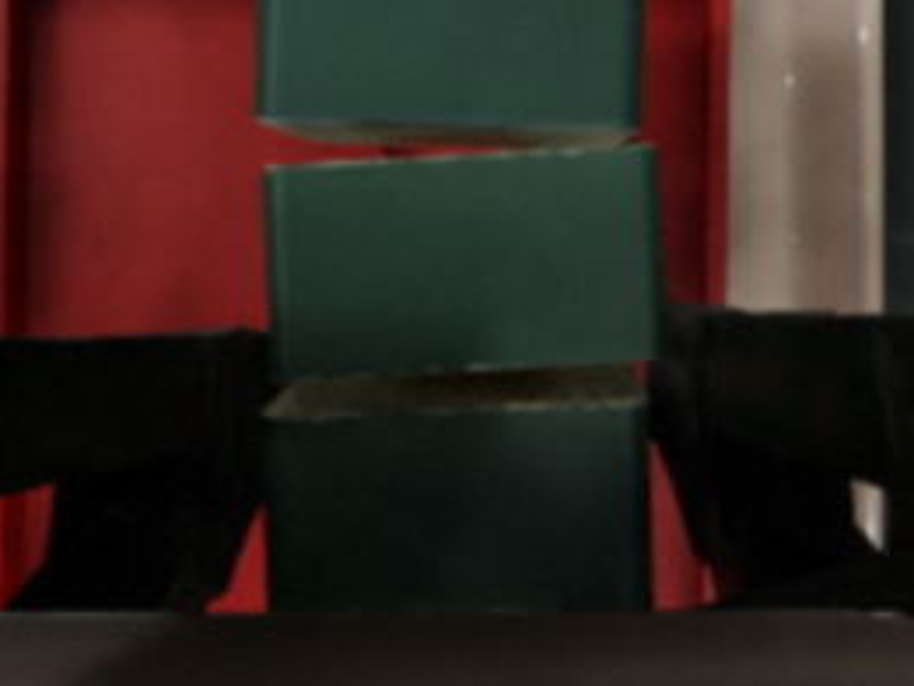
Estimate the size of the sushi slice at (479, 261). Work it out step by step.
Physical size ≈ 3.6 cm
Opposite edges: (266, 274), (665, 250)
Size in the image = √((665 - 266)² + (274 - 250)²) = 400 px
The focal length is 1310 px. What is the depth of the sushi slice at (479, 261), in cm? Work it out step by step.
Distance from the camera = focal length · physical size / size in the image = 1310 · 3.6 / 400 = 11.8 cm
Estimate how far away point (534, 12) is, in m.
0.121
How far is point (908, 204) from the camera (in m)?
0.199
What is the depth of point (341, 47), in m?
0.120
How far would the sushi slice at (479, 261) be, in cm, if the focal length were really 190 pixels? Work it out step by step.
Distance from the camera = focal length · physical size / size in the image = 190 · 3.6 / 400 = 1.7 cm
